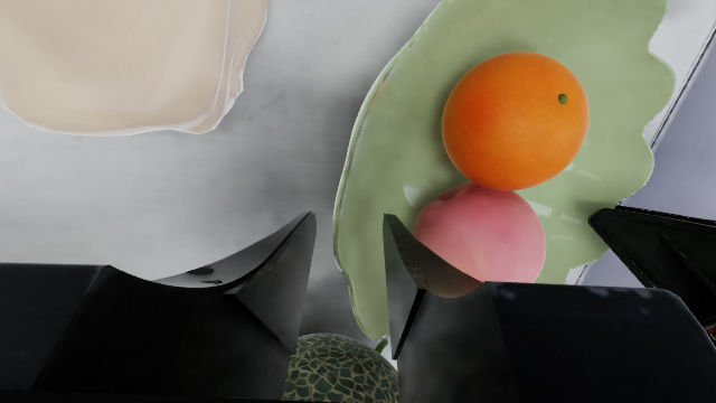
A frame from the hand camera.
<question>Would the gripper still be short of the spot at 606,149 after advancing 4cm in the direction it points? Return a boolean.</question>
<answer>true</answer>
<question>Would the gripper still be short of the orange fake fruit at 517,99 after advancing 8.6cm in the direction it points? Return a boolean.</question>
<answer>false</answer>
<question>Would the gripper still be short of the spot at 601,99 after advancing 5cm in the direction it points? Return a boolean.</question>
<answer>true</answer>
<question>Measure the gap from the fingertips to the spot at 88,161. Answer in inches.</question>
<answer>roughly 4.7in</answer>
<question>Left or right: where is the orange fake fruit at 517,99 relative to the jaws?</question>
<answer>right</answer>
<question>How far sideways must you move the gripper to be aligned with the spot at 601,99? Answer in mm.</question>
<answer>161mm right</answer>
